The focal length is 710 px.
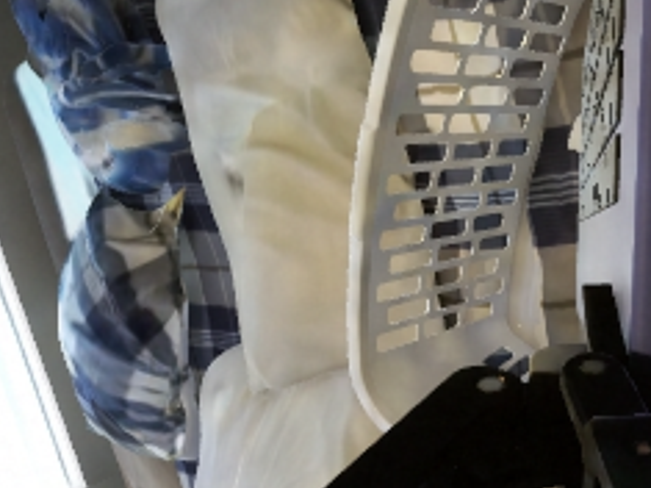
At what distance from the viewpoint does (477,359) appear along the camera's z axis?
0.929 metres

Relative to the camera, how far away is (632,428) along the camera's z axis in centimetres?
9.0

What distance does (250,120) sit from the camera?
1.160 m

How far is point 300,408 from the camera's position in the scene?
1.161 m

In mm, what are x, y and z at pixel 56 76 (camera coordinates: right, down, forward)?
(-477, -307, 1616)

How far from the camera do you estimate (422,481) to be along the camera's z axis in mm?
95

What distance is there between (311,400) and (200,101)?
0.506 m

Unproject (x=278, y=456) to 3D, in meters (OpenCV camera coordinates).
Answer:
(-0.067, 0.334, 1.148)

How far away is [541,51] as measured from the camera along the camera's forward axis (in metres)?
0.833

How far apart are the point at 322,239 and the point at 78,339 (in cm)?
80.7

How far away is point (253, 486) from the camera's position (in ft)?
3.924

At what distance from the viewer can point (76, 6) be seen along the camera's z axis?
156.5 cm
